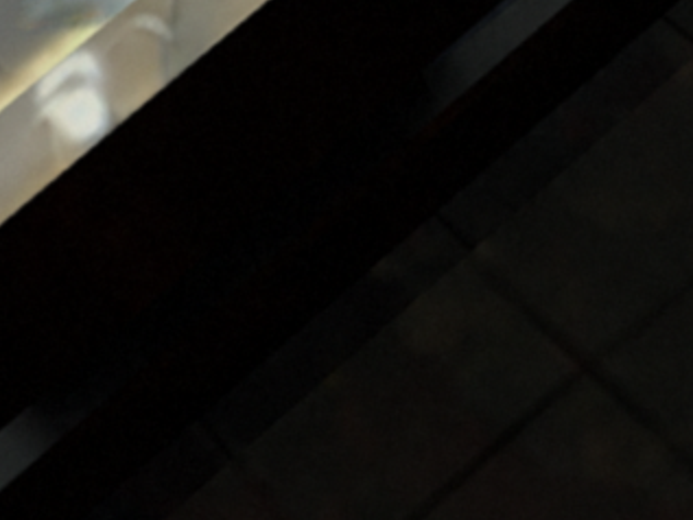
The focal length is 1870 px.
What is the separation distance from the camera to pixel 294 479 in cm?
176.2

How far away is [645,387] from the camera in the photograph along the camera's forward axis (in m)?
1.70

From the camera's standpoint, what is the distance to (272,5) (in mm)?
1636

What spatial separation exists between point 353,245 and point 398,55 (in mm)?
187

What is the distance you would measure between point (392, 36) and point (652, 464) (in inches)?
18.12

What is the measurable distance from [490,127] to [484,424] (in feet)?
0.96

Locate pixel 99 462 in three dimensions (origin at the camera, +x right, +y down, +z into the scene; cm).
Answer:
(-23.2, 18.9, 175.6)

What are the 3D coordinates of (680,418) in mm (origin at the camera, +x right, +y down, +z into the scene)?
(294, 139, 1669)

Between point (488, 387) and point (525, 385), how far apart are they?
35mm

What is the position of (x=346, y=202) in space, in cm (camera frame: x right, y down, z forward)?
(0.0, -5.5, 176.3)

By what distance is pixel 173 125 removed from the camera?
1.65 meters

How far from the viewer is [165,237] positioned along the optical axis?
68.21 inches

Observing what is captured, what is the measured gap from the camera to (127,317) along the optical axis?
1.77 meters

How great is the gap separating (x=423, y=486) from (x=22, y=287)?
1.328ft

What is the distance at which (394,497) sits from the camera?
5.641ft

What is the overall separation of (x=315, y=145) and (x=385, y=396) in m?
0.25

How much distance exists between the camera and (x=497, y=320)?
1780mm

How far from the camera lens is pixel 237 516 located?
1.76m
